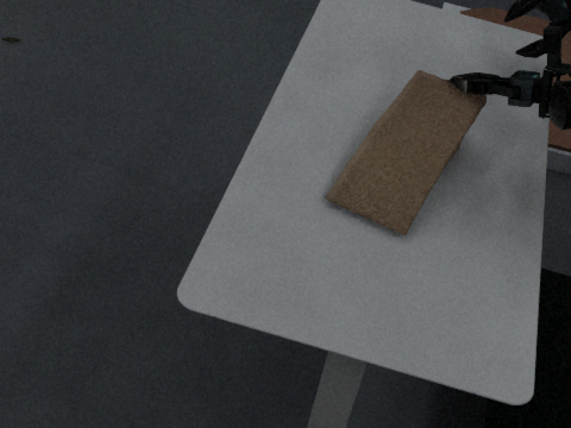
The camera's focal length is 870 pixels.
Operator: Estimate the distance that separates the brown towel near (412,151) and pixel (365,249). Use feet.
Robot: around 0.8 ft
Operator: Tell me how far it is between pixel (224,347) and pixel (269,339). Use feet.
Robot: around 0.4 ft
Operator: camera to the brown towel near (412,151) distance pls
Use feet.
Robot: around 5.4 ft
